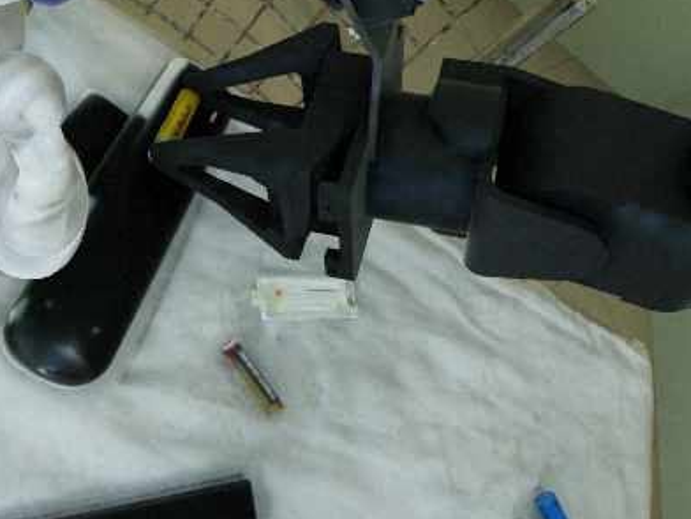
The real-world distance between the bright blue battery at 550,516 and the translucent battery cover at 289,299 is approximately 22.5 centimeters.
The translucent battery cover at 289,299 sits 37.6 centimeters from the camera.
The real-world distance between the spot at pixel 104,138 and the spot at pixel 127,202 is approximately 4.4 centimeters.
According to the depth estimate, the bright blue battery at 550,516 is 43.8 centimeters from the camera.
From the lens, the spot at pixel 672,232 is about 26.7 centimeters away.
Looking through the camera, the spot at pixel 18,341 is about 26.9 centimeters away.
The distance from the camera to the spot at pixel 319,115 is 28.4 centimeters.
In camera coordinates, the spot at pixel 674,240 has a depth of 27.1 centimeters.
